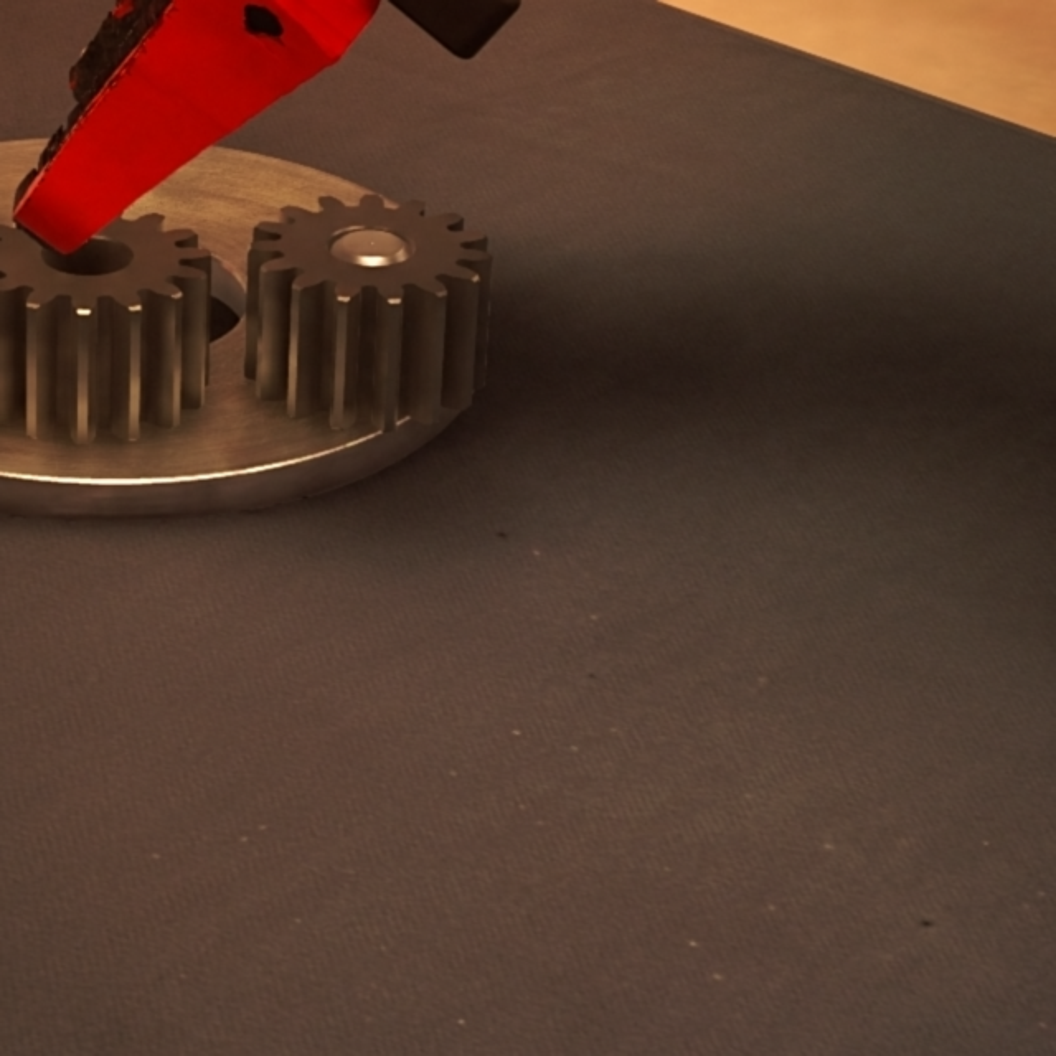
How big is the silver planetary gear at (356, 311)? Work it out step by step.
Actual span ≈ 4.2 cm
Edge pixels: (245, 306), (488, 319)
Apparent span = sqrt((488 - 245)^2 + (319 - 306)^2) = 243 px
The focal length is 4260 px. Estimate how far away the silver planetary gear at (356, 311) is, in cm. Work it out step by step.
Depth = focal length * actual span / apparent span = 4260 * 4.2 / 243 = 73.6 cm
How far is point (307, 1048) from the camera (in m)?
0.591
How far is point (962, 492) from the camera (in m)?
0.741
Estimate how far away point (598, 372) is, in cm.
77.3
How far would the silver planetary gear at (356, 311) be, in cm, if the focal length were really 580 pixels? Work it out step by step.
Depth = focal length * actual span / apparent span = 580 * 4.2 / 243 = 10.0 cm
